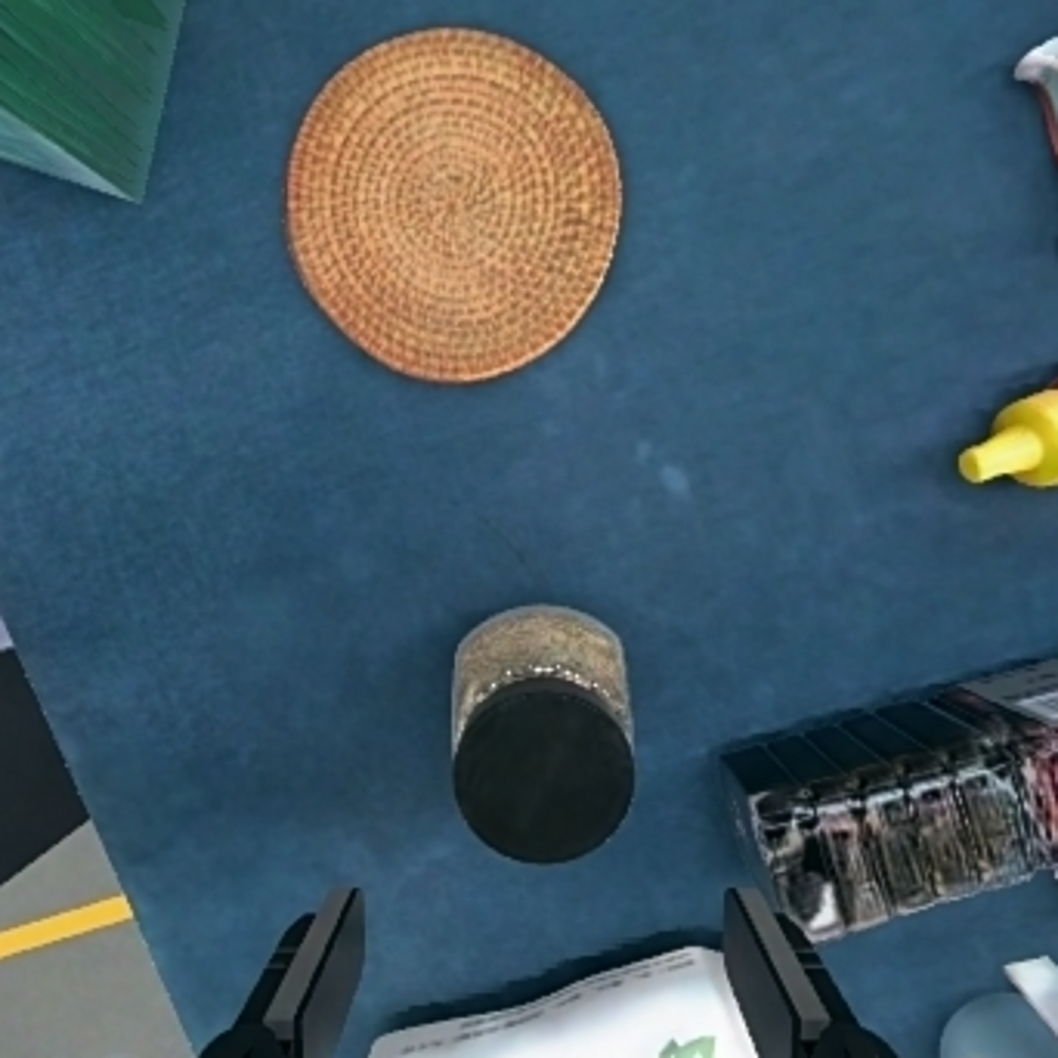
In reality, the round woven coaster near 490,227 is 15.7 centimeters wide.
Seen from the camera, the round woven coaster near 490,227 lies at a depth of 28.2 centimeters.
